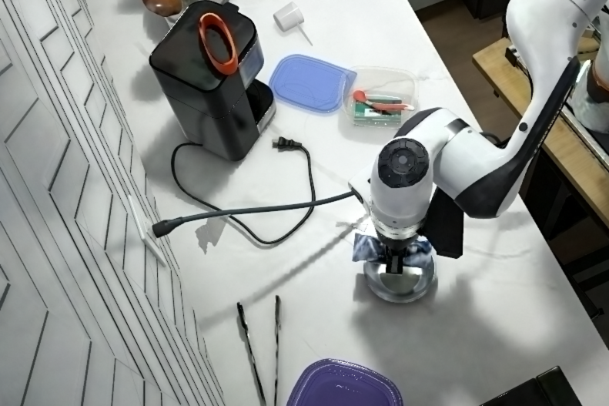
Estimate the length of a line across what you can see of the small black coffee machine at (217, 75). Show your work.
Actual size ≈ 28.7 cm
Edges: (184, 10), (252, 145)
Size in the image = √((252 - 184)² + (145 - 10)²) = 151 px
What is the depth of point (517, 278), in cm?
138.1
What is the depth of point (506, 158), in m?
1.04
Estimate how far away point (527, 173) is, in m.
2.50
